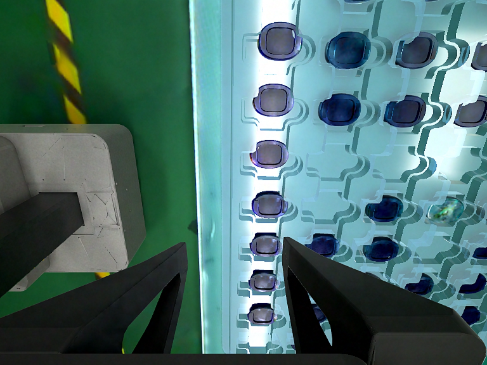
Weighing the watch case at (274, 206) against the point at (201, 25), the one closer to the hand is the watch case at (274, 206).
Looking down the gripper's axis, the fingertips are behind the point at (275, 58) by 4 inches.
Using the gripper's own axes, the move from the fingertips to the point at (274, 167) is 1 inch to the right, 0 inches up and 4 inches forward.
The left/right gap between the gripper fingers and the point at (275, 58) measures 1 inch to the right.
To point straight at the point at (275, 58), the robot's hand shifts in its camera picture up.
